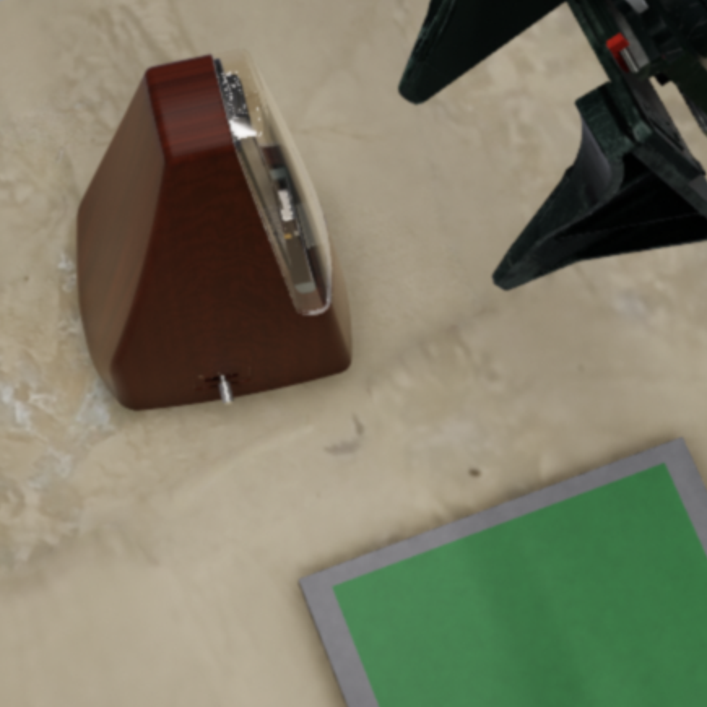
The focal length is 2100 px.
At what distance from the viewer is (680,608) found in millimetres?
876

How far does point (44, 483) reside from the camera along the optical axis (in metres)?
0.90

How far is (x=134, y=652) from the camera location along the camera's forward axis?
873 mm

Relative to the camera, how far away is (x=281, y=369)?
0.89 meters

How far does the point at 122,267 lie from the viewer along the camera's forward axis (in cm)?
82.6

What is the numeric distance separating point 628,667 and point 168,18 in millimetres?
361

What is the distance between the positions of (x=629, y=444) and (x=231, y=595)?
184 millimetres

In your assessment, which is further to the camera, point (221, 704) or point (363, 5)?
point (363, 5)

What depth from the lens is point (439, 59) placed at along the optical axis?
29.28 inches

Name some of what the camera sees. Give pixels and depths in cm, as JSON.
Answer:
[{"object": "brown wooden metronome", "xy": [179, 212], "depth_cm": 76.1}]

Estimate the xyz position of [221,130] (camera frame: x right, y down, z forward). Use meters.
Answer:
(-0.046, -0.078, 0.735)

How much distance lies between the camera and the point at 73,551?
88.6 cm

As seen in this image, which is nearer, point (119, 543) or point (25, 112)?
point (119, 543)

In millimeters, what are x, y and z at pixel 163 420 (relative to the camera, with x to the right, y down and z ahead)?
(-82, 29, 906)

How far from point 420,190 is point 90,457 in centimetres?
19.1

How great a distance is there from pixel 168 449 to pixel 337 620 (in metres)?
0.11

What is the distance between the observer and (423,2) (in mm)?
977
